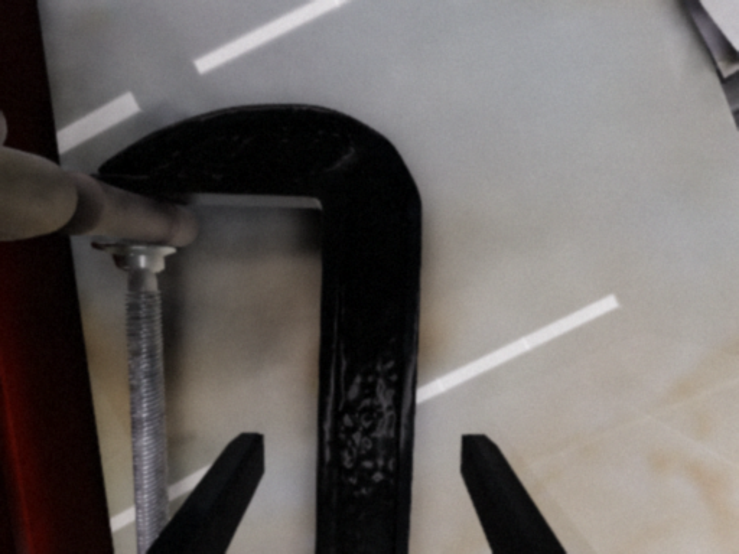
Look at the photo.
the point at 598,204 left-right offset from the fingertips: right by 0.117 m
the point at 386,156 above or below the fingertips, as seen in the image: above
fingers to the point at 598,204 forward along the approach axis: 0.033 m
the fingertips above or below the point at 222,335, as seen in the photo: below
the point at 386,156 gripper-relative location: right by 0.008 m, up by 0.121 m and forward by 0.020 m
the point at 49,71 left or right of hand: left
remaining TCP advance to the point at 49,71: 0.037 m
